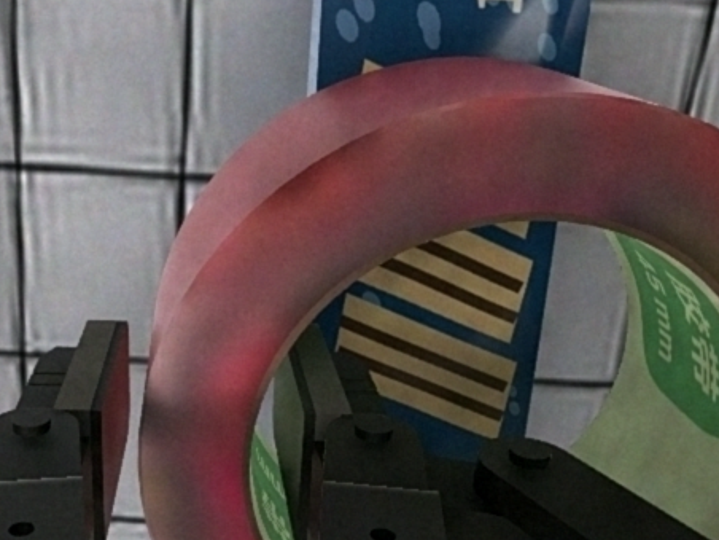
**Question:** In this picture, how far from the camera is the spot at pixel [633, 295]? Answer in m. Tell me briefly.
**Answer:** The spot at pixel [633, 295] sits about 0.180 meters away.

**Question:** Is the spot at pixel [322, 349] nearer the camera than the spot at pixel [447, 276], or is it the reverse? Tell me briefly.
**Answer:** Going with the spot at pixel [322, 349].

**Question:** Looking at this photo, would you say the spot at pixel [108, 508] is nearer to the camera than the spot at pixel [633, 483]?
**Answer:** Yes

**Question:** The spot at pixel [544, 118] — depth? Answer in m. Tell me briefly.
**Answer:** It's about 0.123 meters away.

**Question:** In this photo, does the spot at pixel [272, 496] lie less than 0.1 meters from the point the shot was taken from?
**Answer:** No

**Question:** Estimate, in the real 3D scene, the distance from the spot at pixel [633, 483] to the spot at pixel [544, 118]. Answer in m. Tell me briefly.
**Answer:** Looks like 0.080 meters.

